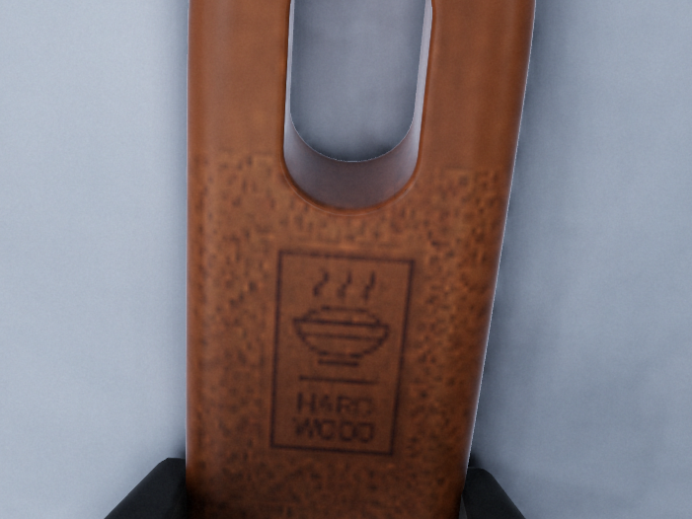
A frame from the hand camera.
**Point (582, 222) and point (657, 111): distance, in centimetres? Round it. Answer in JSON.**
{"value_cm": 1}

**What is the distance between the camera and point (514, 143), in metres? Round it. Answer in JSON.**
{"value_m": 0.09}

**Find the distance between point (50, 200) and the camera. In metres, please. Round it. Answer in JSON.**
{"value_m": 0.10}

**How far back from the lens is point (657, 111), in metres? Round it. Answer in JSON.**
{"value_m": 0.10}

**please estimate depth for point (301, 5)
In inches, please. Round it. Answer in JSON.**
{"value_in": 4}

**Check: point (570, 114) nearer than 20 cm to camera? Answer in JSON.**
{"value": true}

